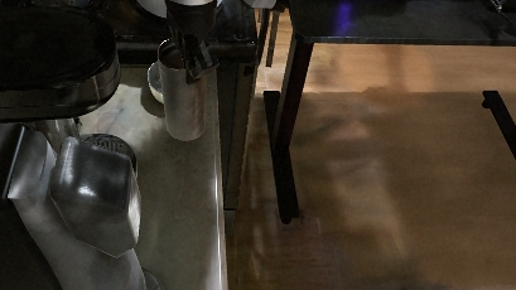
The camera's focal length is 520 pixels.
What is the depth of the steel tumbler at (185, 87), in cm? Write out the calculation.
Actual size ≈ 7.0 cm
Opposite edges: (162, 91), (205, 85)
Apparent size = sqrt((205 - 162)^2 + (91 - 85)^2) = 43 px
Depth = focal length * actual size / apparent size = 520 * 7.0 / 43 = 84.7 cm
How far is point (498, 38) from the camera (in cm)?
128.9
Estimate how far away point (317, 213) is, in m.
1.928
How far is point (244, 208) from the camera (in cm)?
190.3
